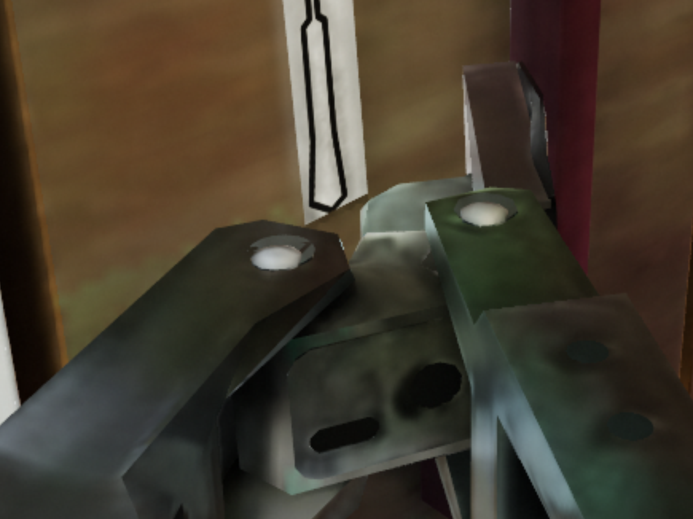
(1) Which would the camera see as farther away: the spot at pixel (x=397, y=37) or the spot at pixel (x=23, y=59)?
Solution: the spot at pixel (x=397, y=37)
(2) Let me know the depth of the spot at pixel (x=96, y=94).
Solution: 20.2cm
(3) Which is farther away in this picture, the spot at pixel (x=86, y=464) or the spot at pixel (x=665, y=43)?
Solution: the spot at pixel (x=665, y=43)
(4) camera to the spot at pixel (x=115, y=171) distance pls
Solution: 20.9cm
